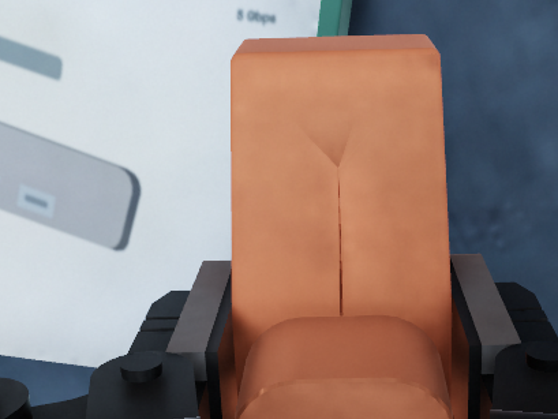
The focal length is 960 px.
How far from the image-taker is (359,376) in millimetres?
116

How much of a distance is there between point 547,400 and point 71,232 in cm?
16.6

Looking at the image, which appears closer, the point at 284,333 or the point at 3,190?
the point at 284,333

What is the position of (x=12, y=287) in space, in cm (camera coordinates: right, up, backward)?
(-6.8, -2.0, -25.0)

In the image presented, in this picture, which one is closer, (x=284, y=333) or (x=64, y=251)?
(x=284, y=333)

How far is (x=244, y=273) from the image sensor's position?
0.445 ft

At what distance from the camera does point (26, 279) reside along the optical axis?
0.250 meters

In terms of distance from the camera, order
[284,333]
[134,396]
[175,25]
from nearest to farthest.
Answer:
[134,396] → [284,333] → [175,25]

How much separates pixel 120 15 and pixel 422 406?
0.482ft

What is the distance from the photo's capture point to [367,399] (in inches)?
4.56

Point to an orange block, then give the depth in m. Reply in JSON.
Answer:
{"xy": [329, 288], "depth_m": 0.134}

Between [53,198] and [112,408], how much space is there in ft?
0.479

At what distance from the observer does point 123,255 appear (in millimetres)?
246

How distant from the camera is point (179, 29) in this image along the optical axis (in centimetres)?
23.2

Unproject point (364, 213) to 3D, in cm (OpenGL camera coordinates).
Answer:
(1.2, -0.1, -13.6)

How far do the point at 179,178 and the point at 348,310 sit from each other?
11.5 centimetres

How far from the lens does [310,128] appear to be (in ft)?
0.458

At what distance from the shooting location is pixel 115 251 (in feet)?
0.808
